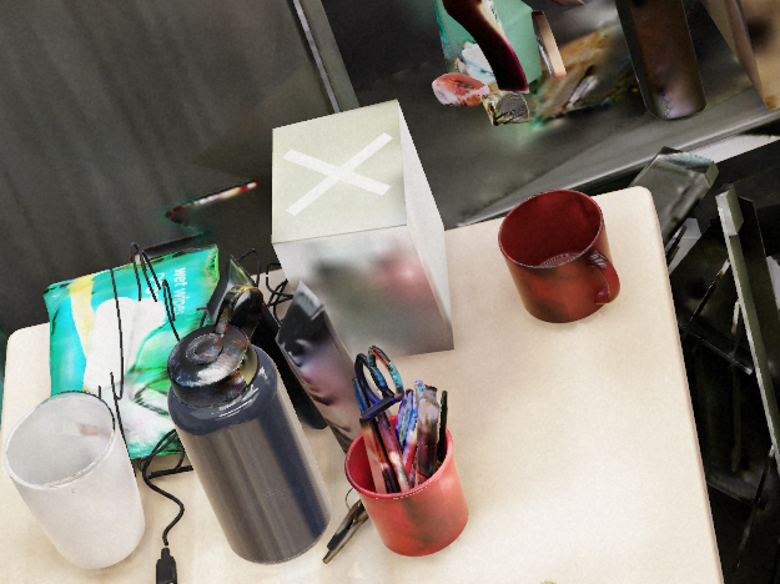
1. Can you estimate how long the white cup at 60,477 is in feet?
Approx. 0.5 feet.
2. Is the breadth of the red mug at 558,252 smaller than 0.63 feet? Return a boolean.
True
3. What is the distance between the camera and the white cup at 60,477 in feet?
Approx. 7.9 feet.
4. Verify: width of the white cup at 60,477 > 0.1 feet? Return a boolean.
True
